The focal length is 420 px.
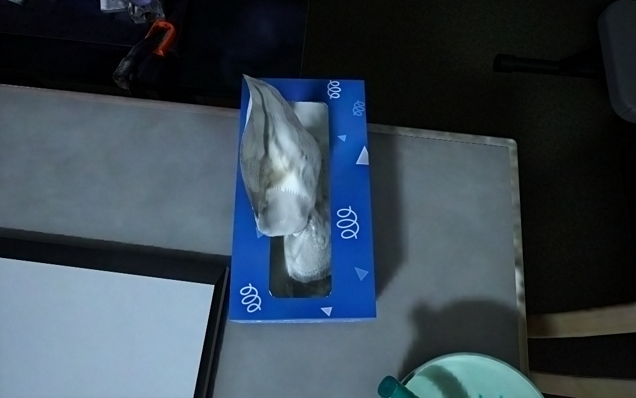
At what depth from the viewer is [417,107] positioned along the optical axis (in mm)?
1379

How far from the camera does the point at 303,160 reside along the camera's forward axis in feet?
1.073

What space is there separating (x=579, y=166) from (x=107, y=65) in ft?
4.491

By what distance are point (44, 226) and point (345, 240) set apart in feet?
1.053

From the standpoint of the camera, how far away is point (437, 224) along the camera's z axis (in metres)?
0.470

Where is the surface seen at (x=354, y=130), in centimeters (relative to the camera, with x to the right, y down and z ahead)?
(3.5, -6.4, 39.7)

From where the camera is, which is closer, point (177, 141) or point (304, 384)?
point (304, 384)

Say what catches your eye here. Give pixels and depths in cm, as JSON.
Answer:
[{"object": "tissue", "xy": [271, 143], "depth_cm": 30.1}, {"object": "chair", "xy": [615, 318], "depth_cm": 43.5}]

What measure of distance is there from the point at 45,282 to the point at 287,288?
0.241 meters

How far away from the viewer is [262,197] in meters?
0.305

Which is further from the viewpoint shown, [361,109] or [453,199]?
[453,199]

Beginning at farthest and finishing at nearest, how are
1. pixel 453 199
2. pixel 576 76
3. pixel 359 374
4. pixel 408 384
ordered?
pixel 576 76
pixel 453 199
pixel 359 374
pixel 408 384

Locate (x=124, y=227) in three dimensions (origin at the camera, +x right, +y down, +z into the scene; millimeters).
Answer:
(-205, 31, 449)

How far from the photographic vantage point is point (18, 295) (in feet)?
1.344

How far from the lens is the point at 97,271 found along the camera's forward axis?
42.0cm

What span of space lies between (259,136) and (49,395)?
1.041ft

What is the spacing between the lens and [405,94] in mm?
1392

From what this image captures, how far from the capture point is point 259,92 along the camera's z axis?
0.291 meters
